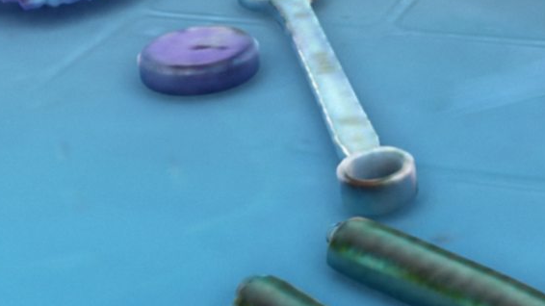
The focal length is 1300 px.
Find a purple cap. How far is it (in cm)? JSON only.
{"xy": [170, 68], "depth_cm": 40.1}
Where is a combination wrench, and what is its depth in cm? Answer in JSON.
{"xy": [360, 171], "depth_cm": 34.2}
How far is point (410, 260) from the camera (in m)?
0.290
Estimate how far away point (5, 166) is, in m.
0.367
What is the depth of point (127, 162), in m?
0.366
